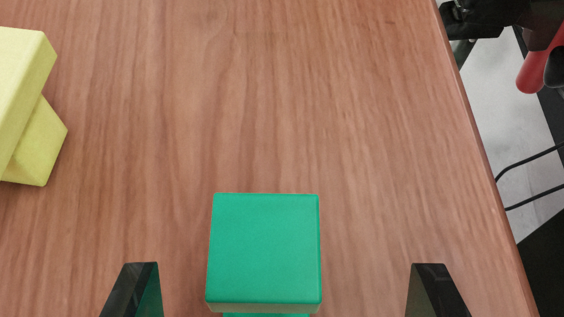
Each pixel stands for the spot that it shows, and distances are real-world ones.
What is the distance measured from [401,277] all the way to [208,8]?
16.2 cm

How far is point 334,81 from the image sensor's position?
0.227 m

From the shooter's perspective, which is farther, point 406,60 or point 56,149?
point 406,60

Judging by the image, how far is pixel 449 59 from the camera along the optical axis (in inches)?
9.24

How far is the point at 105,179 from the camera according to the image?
20.0 cm

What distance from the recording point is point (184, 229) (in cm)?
19.1

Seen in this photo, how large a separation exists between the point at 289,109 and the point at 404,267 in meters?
0.085

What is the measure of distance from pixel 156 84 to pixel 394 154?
0.372 ft

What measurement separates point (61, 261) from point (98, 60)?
99 millimetres

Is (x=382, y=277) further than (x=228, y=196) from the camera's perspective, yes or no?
Yes

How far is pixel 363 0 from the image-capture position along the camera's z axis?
25.3 cm

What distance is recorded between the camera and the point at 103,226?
0.191 metres

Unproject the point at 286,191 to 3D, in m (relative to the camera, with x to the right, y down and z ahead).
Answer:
(0.002, 0.014, 0.199)

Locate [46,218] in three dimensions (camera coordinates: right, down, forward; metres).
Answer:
(-0.094, 0.024, 0.192)

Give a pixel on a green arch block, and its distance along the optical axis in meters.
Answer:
(272, 278), 0.120 meters

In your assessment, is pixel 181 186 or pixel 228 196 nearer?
pixel 228 196

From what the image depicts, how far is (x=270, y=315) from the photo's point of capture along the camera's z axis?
0.525 ft

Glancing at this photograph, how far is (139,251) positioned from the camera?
18.6 centimetres
